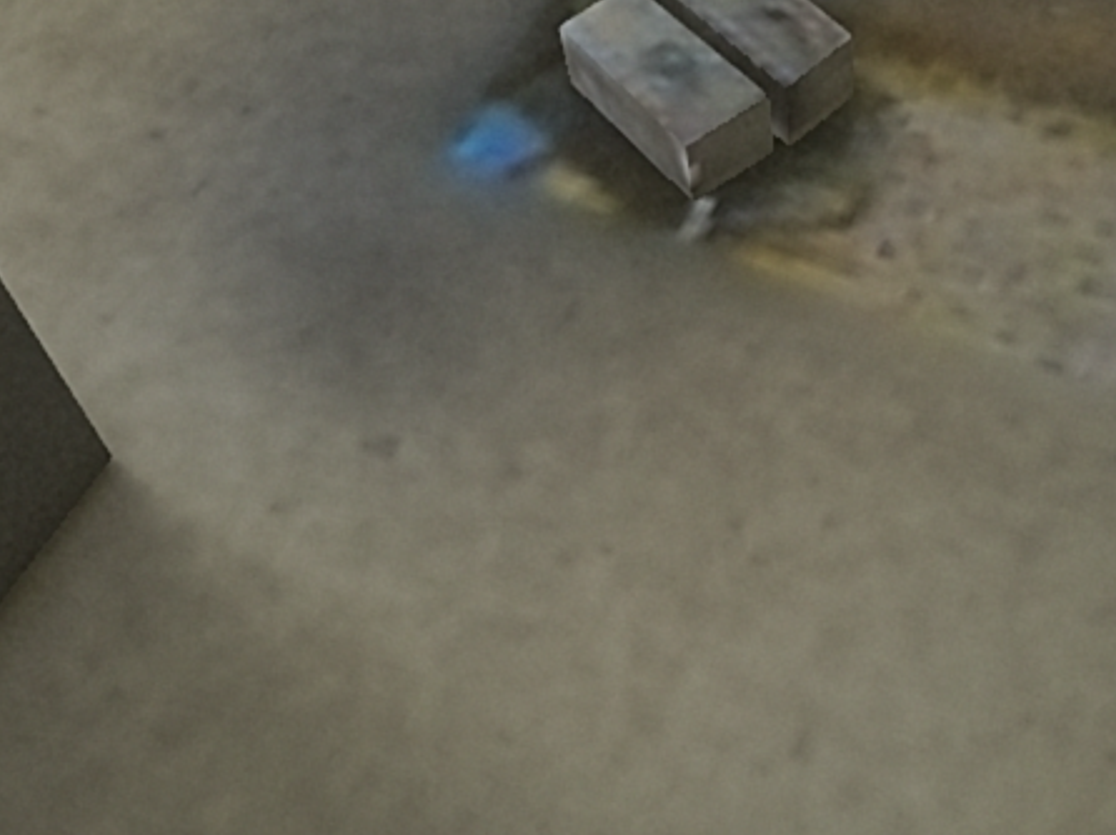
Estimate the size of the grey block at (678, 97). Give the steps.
Real span ~ 8.2 cm
Opposite edges: (588, 7), (747, 167)
Span in the image = sqrt((747 - 588)**2 + (167 - 7)**2) = 226 px
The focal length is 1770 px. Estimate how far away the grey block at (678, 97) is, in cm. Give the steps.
Distance from the camera = focal length * real span / span in the image = 1770 * 8.2 / 226 = 64.2 cm
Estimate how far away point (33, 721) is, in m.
0.525
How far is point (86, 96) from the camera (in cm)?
68.9
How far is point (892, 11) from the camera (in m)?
0.660
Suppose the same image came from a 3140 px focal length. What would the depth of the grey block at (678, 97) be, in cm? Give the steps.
Distance from the camera = focal length * real span / span in the image = 3140 * 8.2 / 226 = 113.9 cm
